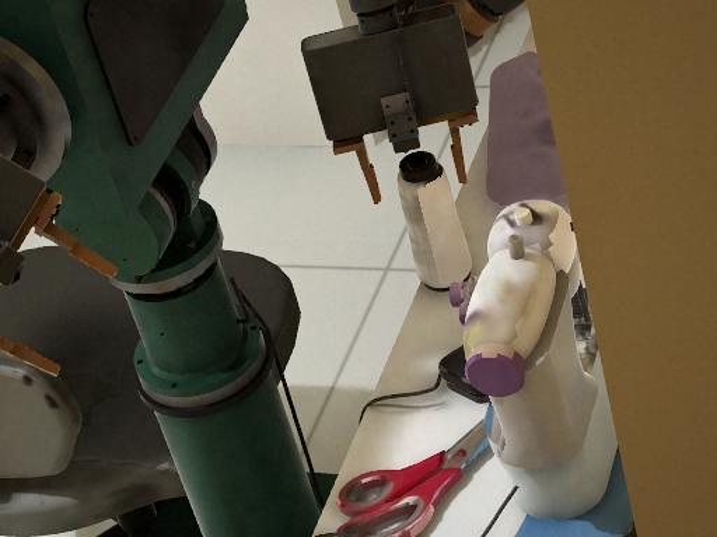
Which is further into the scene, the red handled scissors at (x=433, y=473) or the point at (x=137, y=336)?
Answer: the point at (x=137, y=336)
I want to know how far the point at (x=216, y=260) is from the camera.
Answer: about 210 centimeters
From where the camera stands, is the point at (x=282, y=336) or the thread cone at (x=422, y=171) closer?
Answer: the thread cone at (x=422, y=171)
